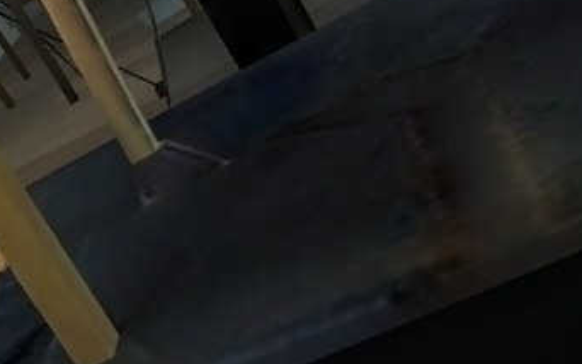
Point (402, 12) or point (251, 232), farther from camera?
Answer:
Point (402, 12)
Point (327, 186) or point (450, 346), farther from camera?
Answer:
Point (327, 186)
Point (102, 164) or point (157, 283), farther from camera?
Answer:
Point (102, 164)
Give the depth of point (387, 4) relative to the camera. Use m.
Answer:
Around 1.17 m
What is the direct line distance between point (450, 346) and point (402, 12), in m?
Answer:
Around 0.52 m
